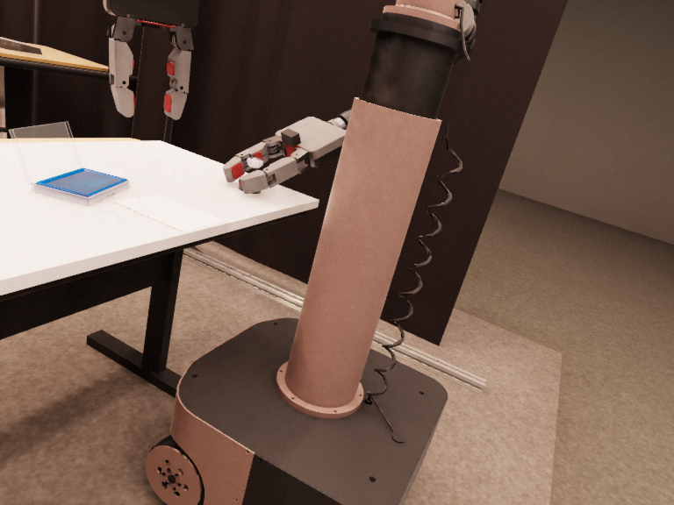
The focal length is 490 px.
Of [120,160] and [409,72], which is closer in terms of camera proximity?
[409,72]

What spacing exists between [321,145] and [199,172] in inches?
11.14

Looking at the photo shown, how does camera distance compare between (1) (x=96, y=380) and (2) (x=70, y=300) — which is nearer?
(2) (x=70, y=300)

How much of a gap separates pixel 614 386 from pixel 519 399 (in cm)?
55.7

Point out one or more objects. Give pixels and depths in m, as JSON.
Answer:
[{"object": "white paper sheet", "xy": [153, 209], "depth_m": 0.806}]

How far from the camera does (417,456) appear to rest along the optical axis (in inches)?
36.68

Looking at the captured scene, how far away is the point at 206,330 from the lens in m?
1.616

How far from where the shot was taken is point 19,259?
557mm

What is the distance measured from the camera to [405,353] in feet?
5.767

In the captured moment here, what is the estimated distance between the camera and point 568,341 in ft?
7.449

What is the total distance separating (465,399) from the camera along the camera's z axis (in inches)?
63.53

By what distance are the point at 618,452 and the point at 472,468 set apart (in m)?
0.577

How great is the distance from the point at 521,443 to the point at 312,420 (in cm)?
82.9

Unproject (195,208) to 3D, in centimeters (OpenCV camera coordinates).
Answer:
(-25.1, -7.8, 86.9)

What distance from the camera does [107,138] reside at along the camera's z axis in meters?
1.255

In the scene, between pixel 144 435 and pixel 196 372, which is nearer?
pixel 196 372

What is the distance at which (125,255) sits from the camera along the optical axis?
2.153 feet

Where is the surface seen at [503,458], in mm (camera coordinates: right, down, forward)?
(468, 582, 1382)
